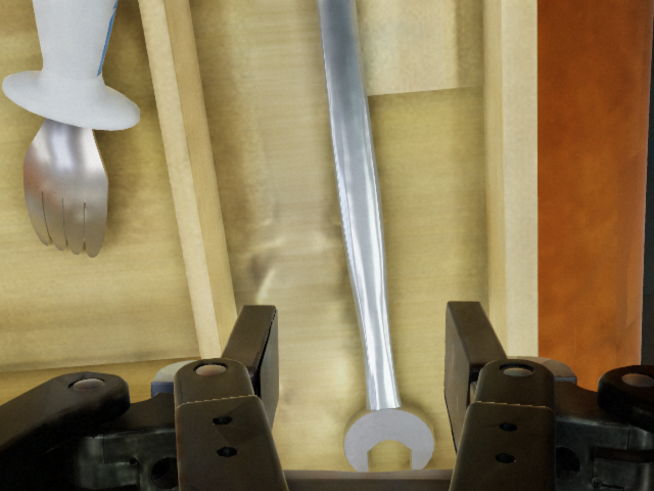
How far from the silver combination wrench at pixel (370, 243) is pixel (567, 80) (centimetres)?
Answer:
17.6
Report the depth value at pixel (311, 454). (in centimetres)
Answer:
29.0
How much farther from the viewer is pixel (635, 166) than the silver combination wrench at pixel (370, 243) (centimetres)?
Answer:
18.3
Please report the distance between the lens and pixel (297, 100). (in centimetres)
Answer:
24.4
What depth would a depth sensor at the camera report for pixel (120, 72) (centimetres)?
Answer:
24.1
